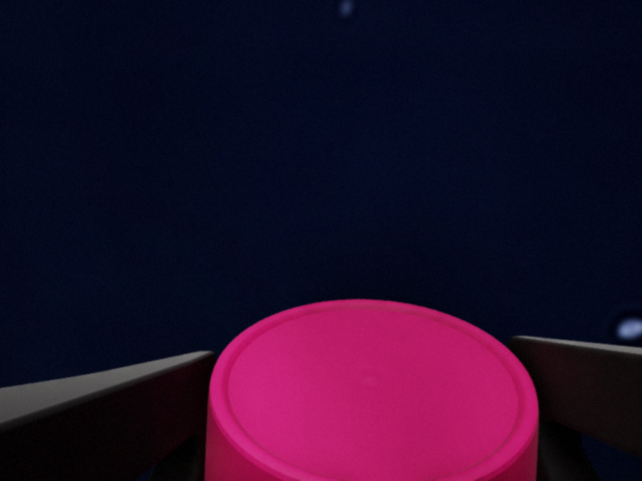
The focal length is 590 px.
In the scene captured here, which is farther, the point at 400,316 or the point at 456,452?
the point at 400,316

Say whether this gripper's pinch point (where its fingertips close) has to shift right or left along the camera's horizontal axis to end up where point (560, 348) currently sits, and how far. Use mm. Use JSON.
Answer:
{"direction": "right", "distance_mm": 23}

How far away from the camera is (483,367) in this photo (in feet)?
0.26

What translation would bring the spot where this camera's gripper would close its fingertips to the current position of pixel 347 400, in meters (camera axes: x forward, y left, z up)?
(-0.021, 0.003, 0.003)

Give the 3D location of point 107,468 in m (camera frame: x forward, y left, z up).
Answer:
(0.050, 0.018, -0.019)

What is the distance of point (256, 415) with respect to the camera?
0.230 feet

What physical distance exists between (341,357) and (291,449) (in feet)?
0.06

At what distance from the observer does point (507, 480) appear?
0.207 feet

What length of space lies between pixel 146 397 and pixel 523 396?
0.04m

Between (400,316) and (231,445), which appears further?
(400,316)

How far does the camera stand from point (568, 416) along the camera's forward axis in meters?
0.07

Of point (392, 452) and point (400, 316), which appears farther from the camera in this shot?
point (400, 316)

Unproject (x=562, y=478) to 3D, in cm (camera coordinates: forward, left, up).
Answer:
(7.5, -3.1, -3.0)

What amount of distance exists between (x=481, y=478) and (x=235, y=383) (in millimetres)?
32

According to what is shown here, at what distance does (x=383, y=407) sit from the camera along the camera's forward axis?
0.07 meters

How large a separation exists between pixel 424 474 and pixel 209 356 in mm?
38

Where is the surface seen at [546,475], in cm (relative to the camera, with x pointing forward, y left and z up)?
(7.6, -2.9, -3.0)

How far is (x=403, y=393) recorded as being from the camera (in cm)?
7.4

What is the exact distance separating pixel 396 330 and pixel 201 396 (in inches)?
1.18

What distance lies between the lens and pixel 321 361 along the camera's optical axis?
0.08 meters

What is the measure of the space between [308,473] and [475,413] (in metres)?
0.02

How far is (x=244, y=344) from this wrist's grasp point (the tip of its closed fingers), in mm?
21

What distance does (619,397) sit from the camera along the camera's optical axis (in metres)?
0.06

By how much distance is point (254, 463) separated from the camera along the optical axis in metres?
0.06
